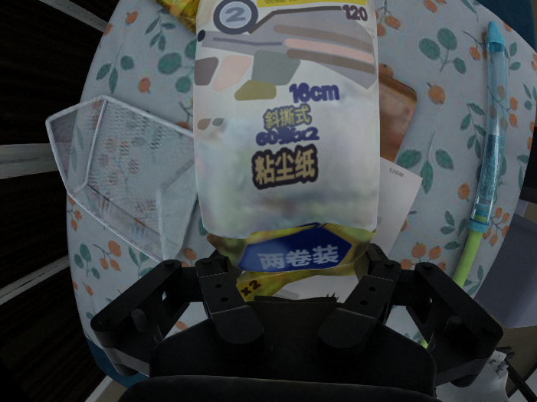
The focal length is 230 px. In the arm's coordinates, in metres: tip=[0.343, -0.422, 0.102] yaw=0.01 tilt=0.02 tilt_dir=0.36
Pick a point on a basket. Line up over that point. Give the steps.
Basket: pixel (97, 141)
Going straight down, the gripper lands at: (299, 233)
Gap right in the picture ≈ -0.292 m
Gap up in the picture ≈ 0.089 m
Picture right, in the arm's axes = (cos(yaw), sin(yaw)) = (cos(0.01), sin(0.01)) = (1.000, 0.010)
Picture up, in the arm's axes = (-sin(yaw), cos(yaw)) = (-0.010, 1.000)
Move = gap right * picture right + gap up * picture up = -0.292 * (1.000, 0.010) + 0.089 * (-0.010, 1.000) = (-0.293, 0.086) m
Goal = tip + move = (0.343, -0.422) + (-0.293, 0.086) = (0.050, -0.336) m
Distance to move = sqrt((-0.293)^2 + 0.086^2) = 0.305 m
Lined up to begin with (within 0.02 m)? 0.305 >= 0.02, so no
